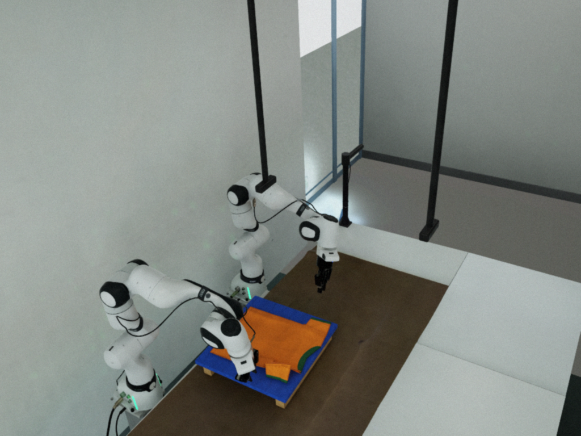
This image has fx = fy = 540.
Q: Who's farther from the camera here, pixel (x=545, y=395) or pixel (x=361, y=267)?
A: Pixel (x=361, y=267).
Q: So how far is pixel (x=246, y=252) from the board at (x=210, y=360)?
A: Around 0.60 m.
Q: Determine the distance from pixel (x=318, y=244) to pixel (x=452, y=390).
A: Around 0.82 m.
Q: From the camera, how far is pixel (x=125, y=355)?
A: Around 2.12 m.
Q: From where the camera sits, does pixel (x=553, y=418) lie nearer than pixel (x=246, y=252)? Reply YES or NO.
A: YES.
